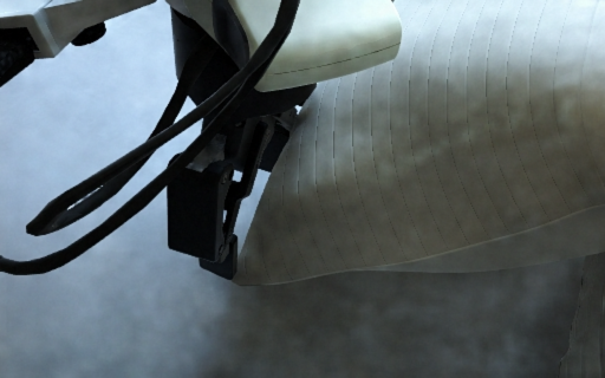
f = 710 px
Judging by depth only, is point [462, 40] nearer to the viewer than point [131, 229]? Yes
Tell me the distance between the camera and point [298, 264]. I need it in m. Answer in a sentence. I'd say 0.410 m.
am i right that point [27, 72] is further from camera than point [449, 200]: Yes
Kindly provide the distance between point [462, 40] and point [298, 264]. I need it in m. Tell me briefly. approx 0.154 m
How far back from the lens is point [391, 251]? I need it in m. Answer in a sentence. The depth is 0.381 m.
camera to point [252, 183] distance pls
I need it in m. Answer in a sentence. I'd estimate 0.383 m.
